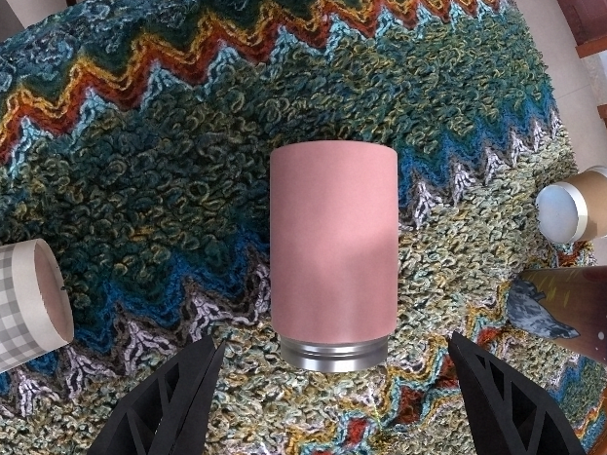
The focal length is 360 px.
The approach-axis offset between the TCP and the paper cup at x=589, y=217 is 14 cm.
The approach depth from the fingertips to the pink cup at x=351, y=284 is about 4 cm.
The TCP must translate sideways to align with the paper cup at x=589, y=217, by 22 cm to the right.
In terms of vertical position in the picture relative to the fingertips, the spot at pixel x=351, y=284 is further up.
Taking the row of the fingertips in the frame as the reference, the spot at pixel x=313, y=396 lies below it.
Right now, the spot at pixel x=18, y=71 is 23 cm from the gripper tips.
